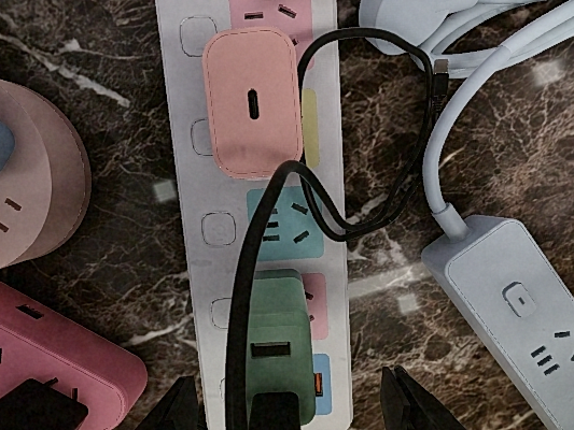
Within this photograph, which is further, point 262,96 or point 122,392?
point 122,392

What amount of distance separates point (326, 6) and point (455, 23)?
2.61 inches

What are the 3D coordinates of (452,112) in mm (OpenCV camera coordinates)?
(74, -46, 125)

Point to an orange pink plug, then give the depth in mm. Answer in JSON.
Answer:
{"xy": [261, 62], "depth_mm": 78}

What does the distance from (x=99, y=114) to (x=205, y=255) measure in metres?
0.101

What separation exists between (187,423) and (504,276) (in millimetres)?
150

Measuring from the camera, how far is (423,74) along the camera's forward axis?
0.494 ft

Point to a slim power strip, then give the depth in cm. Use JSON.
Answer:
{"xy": [529, 314], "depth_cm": 13.9}

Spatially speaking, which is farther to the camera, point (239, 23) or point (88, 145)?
point (88, 145)

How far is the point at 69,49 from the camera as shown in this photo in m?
0.141

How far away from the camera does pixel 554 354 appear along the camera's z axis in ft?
0.474

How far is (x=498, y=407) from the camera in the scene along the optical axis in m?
0.180

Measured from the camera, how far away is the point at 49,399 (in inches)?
4.91

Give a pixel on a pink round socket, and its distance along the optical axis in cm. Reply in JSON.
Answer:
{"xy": [7, 226], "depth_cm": 12.4}

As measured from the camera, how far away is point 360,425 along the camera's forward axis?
178 mm

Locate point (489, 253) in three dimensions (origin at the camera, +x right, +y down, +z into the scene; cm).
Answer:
(9.7, 1.8, 13.6)

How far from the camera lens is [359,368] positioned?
6.79 inches

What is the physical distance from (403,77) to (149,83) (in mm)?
138

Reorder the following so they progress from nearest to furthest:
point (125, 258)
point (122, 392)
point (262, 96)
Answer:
point (262, 96), point (122, 392), point (125, 258)

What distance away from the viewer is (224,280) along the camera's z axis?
5.09 inches
